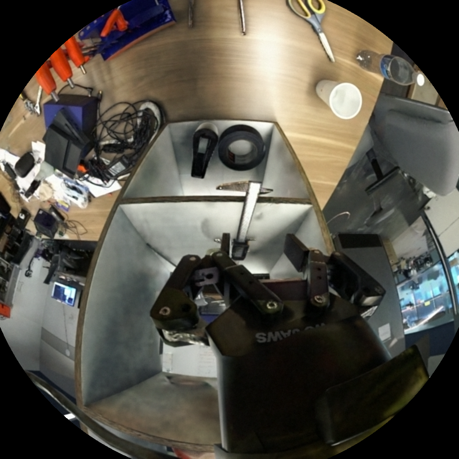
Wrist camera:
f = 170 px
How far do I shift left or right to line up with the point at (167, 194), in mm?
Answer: 188 mm to the left
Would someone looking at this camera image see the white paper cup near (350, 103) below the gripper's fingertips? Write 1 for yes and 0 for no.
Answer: 0
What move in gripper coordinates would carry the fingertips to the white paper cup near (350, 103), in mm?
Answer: 266 mm to the right; 249 mm up; 194 mm forward
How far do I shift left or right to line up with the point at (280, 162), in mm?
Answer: 99 mm to the right
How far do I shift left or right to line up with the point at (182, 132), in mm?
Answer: 149 mm to the left
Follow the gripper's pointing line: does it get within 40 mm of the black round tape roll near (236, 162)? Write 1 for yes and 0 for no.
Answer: 0
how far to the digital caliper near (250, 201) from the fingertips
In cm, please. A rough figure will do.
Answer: ~7 cm
